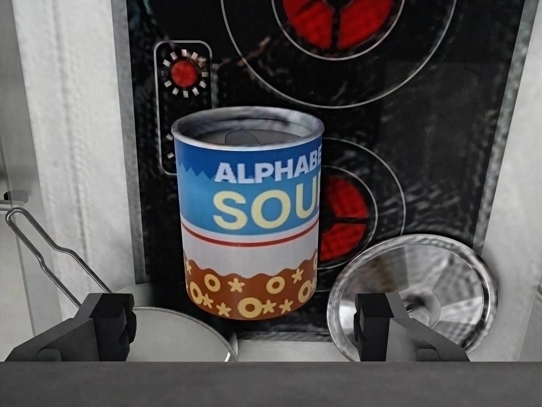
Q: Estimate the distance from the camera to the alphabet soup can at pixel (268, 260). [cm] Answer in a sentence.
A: The depth is 21.6 cm.
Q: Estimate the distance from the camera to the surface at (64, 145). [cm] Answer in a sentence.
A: The depth is 26.7 cm.
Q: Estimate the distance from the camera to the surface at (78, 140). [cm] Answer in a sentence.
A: The depth is 26.6 cm.
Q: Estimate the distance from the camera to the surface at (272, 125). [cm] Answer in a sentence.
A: The depth is 25.1 cm.
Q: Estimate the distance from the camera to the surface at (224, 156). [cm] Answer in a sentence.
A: The depth is 19.8 cm.
